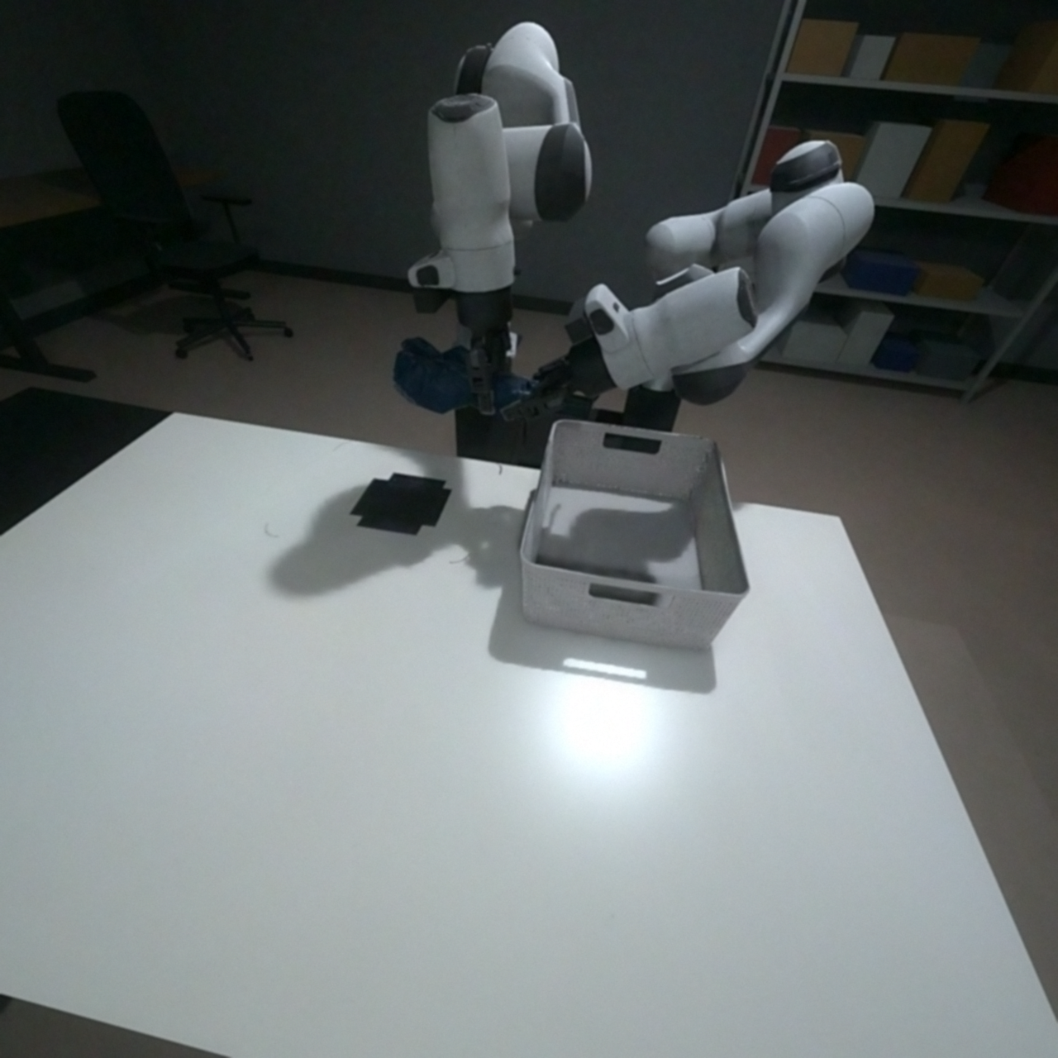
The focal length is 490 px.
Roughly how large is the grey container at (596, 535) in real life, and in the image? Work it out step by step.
Real span ≈ 29.0 cm
Edge pixels: (527, 521), (742, 550)
Apparent span = √((742 − 527)² + (550 − 521)²) = 217 px
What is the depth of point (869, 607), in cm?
74.6
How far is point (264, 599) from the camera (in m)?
0.688
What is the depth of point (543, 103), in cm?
67.4
